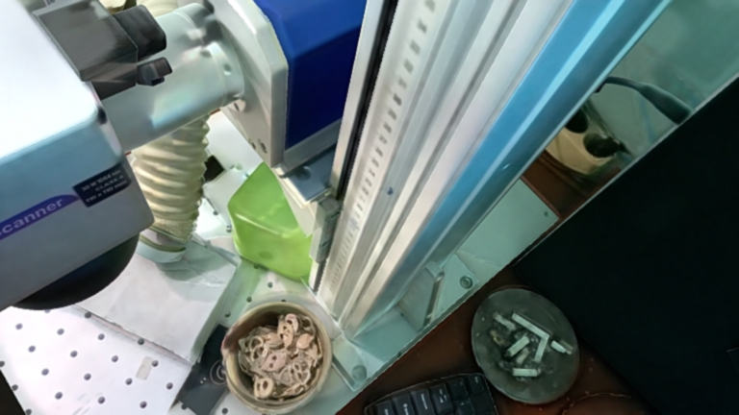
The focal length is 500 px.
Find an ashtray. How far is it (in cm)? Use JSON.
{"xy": [496, 370], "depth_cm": 53.0}
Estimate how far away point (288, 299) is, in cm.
51.4
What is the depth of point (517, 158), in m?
0.29
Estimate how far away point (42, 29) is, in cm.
19.3
